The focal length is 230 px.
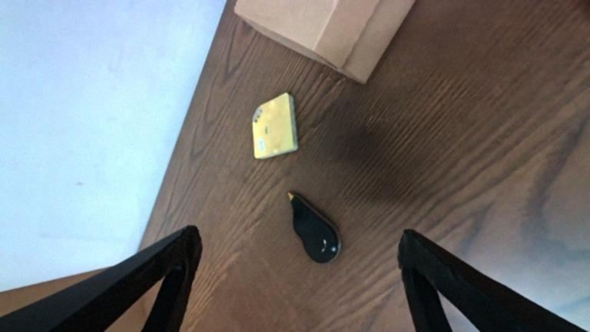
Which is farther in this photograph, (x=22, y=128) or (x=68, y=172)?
(x=68, y=172)

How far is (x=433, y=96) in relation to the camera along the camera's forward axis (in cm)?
21.2

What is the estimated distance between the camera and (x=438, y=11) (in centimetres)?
21.2

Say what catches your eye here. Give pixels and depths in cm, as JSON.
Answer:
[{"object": "black correction tape", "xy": [316, 241], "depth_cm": 27.1}]

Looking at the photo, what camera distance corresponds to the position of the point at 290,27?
197 millimetres

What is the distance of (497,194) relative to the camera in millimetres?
180

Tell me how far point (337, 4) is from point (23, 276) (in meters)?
0.912

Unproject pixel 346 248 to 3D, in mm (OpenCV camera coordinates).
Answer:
(58, 94, 263)

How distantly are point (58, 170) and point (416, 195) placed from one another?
25.85 inches

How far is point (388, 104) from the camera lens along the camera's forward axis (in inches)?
9.39

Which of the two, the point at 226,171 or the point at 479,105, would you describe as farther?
the point at 226,171

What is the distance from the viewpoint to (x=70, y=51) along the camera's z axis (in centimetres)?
37.6

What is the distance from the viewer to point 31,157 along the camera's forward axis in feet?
1.426

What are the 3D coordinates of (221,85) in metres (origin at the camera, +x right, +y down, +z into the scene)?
(-0.145, -0.159, 0.455)

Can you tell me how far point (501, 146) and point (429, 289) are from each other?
0.531 feet

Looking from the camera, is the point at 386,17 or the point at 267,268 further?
the point at 267,268

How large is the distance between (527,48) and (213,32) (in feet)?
1.639

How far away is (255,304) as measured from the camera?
36.0 centimetres
